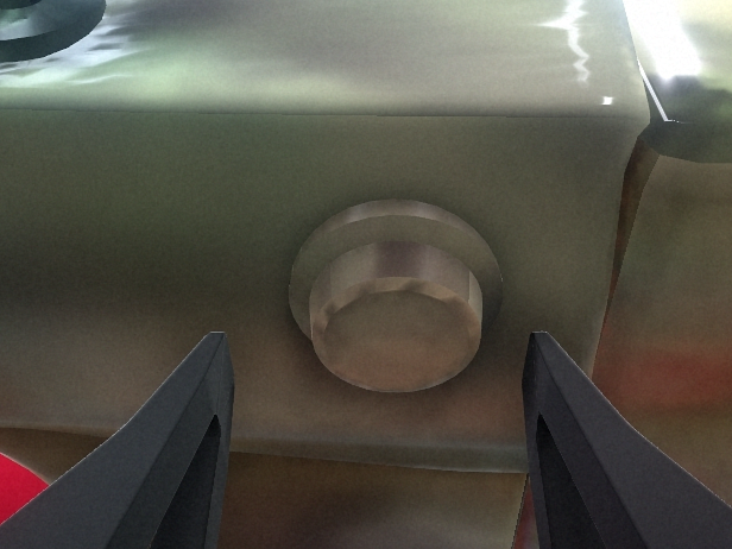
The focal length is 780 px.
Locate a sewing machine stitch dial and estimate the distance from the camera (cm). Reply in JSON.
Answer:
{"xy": [389, 286], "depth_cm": 12.8}

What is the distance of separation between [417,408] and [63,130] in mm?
88

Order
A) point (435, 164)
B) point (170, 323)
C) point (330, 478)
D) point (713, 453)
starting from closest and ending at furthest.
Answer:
1. point (435, 164)
2. point (170, 323)
3. point (713, 453)
4. point (330, 478)

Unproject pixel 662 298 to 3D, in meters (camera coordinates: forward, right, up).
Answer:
(0.141, 0.054, -0.004)

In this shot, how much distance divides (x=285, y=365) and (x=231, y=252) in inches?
1.15

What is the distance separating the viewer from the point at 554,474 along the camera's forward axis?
0.129 metres

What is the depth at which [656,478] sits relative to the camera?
9.5 cm

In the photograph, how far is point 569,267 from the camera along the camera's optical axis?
0.141m

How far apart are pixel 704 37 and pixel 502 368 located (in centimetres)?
7.6

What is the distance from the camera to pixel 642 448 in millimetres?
101

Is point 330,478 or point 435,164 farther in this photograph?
point 330,478

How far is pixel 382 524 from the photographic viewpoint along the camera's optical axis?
20.8cm

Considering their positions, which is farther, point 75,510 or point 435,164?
point 435,164

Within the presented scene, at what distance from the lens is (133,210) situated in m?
0.139

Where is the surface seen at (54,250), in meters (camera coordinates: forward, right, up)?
(0.144, -0.057, 0.004)

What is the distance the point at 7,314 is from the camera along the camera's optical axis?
155 mm

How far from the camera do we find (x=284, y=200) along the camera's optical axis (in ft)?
0.446

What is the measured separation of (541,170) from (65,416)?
11.9cm
